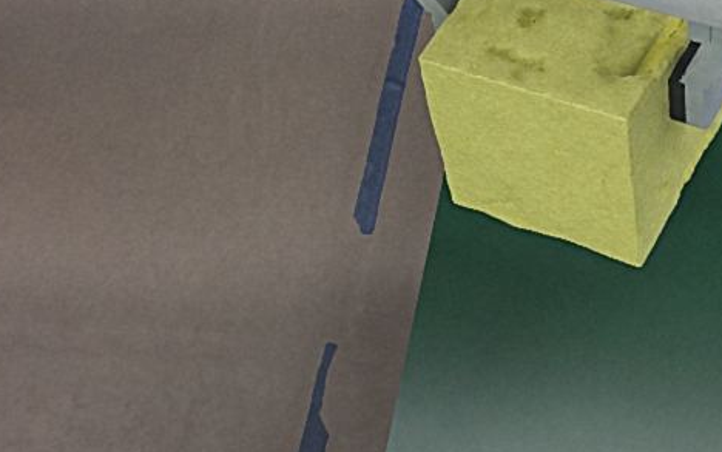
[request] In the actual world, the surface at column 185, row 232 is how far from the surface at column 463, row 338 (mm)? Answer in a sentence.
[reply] It's about 183 mm.
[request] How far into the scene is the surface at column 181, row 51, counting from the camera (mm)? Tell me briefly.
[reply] Close to 655 mm.
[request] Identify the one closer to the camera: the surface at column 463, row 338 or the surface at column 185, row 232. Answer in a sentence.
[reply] That's the surface at column 463, row 338.
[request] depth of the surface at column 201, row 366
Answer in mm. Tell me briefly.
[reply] Roughly 548 mm.
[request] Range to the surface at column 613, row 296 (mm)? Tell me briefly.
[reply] Depth: 441 mm.
